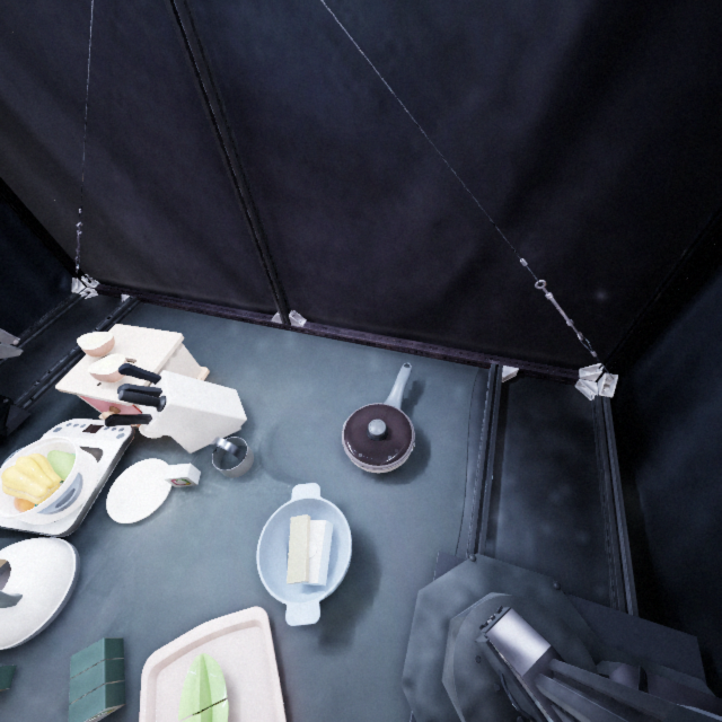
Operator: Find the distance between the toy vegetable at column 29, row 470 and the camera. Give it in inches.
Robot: approximately 18.0 in
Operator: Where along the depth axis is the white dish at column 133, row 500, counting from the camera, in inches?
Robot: approximately 20.8 in
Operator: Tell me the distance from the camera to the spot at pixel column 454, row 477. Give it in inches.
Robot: approximately 20.1 in
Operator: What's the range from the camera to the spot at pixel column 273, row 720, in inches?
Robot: approximately 14.3 in
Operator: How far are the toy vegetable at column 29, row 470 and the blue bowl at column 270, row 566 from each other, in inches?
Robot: approximately 13.7 in
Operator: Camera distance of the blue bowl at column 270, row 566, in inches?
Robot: approximately 17.1 in
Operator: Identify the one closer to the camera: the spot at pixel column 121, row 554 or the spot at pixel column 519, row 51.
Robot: the spot at pixel column 519, row 51
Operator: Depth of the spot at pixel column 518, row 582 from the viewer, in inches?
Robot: approximately 15.6 in
